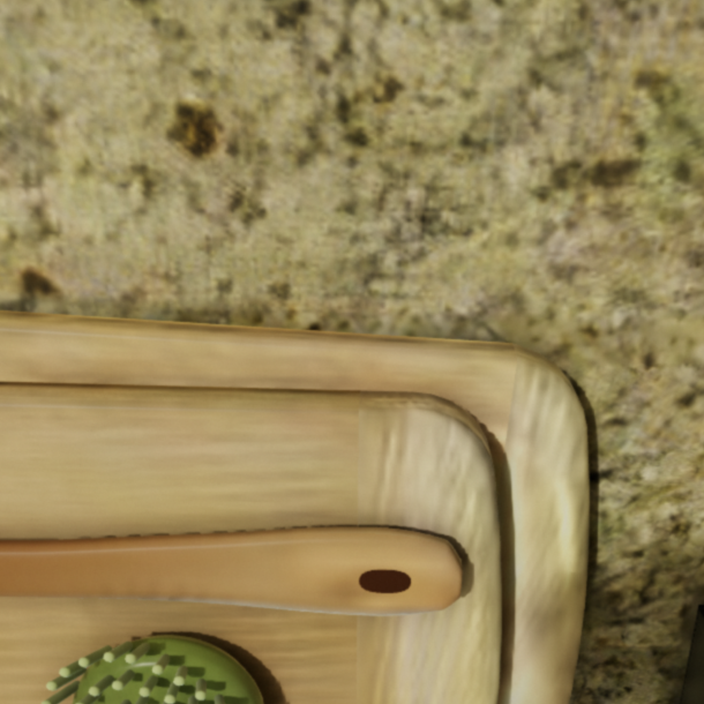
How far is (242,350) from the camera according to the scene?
11.02 inches

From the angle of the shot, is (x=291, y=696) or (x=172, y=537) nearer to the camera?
(x=172, y=537)

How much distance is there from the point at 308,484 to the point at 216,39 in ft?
0.459

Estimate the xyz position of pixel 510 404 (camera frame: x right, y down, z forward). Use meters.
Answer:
(0.055, 0.018, 0.283)

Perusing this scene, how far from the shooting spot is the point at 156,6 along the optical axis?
0.848ft

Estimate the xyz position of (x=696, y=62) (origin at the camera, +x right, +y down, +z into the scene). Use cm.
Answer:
(10.6, -8.9, 25.5)

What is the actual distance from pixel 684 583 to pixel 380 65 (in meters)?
0.235

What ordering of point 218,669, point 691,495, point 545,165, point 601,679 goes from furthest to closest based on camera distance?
point 601,679 > point 691,495 > point 218,669 > point 545,165

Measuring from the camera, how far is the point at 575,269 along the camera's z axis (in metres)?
0.281

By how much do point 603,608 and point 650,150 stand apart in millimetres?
187

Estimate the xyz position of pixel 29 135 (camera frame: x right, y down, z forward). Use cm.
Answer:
(-9.9, -6.6, 27.4)

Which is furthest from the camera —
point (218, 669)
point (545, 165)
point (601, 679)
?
point (601, 679)

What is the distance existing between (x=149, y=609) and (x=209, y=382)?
0.089 meters

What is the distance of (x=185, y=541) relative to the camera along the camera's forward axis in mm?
279

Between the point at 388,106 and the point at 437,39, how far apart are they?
24mm

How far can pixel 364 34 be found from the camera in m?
0.258

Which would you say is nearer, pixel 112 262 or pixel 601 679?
pixel 112 262

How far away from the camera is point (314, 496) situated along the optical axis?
28.0 cm

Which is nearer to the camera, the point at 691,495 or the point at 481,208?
the point at 481,208

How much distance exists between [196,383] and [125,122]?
0.275ft

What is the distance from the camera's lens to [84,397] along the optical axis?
274 mm

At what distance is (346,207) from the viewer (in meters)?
0.277

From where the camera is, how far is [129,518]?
28.6cm
